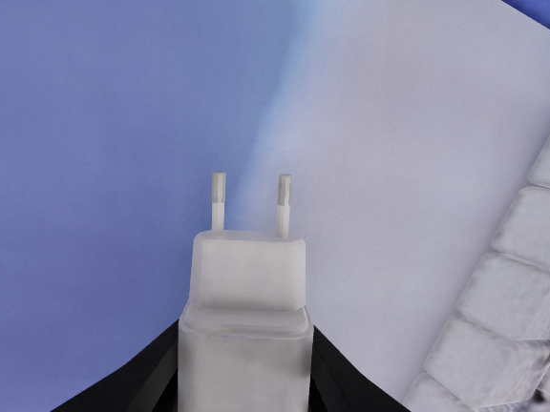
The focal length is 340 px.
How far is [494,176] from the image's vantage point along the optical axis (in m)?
0.183

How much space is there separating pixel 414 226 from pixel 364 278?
3.5 centimetres

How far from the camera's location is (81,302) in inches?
4.45

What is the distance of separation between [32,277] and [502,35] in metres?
0.212

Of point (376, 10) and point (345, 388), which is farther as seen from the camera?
point (376, 10)

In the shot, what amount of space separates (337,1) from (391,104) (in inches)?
1.80

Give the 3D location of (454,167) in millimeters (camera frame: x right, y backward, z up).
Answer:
(85, -169, 19)

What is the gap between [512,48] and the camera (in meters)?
0.164

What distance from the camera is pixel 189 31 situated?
0.344 feet

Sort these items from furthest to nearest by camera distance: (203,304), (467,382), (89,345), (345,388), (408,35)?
(467,382), (408,35), (89,345), (203,304), (345,388)

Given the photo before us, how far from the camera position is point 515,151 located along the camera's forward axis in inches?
7.26

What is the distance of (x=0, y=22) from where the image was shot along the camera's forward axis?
0.279ft

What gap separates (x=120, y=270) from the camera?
0.380ft

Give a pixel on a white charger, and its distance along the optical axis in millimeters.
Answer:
(270,360), 89 millimeters

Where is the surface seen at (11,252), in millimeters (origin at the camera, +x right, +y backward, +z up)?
(-82, -100, -14)

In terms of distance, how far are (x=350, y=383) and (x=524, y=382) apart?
169 mm

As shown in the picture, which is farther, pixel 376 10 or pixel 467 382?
pixel 467 382

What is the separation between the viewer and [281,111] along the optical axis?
0.125 metres
